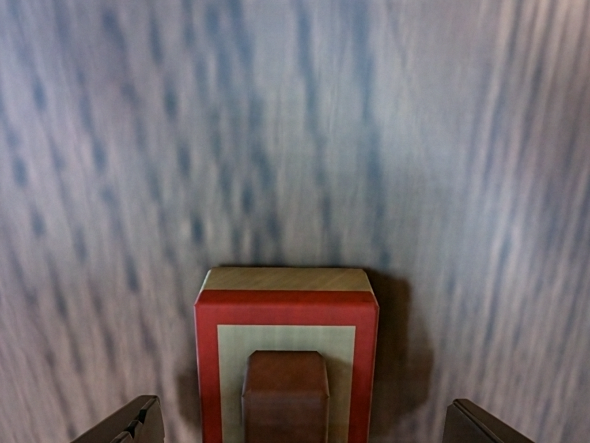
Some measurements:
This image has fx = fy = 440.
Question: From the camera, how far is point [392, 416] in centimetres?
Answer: About 10.2 cm from the camera.

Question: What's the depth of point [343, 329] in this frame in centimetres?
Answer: I'd say 7.6 cm.

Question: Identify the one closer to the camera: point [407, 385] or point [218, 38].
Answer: Point [218, 38], it seems.

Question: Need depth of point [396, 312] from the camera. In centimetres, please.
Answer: Point [396, 312] sits about 9.4 cm away.

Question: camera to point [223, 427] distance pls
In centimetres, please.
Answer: It's 8.2 cm away.

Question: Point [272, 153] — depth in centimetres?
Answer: Point [272, 153] sits about 8.3 cm away.

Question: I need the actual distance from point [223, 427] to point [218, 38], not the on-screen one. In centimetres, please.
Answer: 7.0 cm

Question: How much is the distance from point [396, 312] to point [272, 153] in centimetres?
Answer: Best guess: 4.2 cm.

